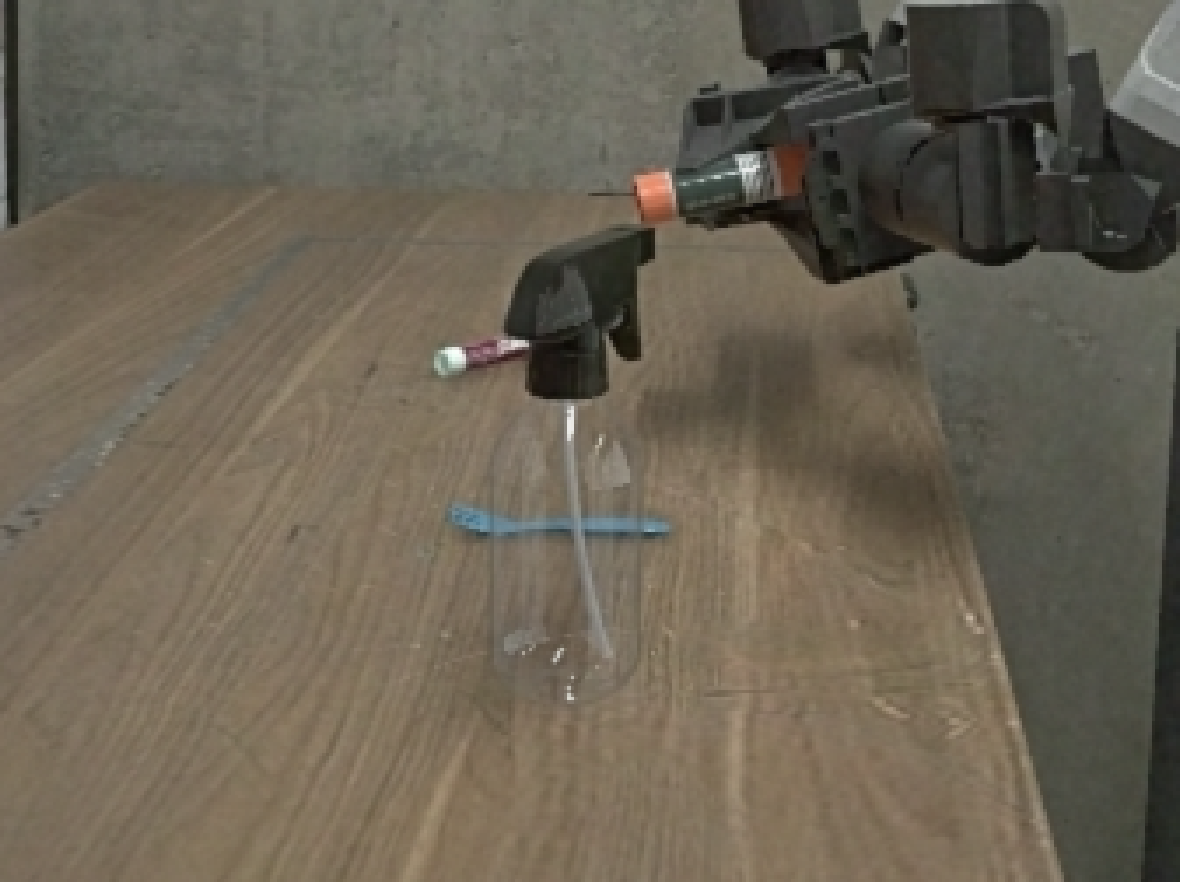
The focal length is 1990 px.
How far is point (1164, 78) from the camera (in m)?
0.859
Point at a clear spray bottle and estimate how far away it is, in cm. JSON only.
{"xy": [561, 477], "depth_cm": 75.4}
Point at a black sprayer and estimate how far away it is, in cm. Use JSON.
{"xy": [568, 351], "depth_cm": 76.1}
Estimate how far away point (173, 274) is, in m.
1.487
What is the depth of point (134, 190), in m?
1.804
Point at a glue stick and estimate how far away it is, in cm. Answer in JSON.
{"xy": [667, 201], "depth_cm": 105.0}
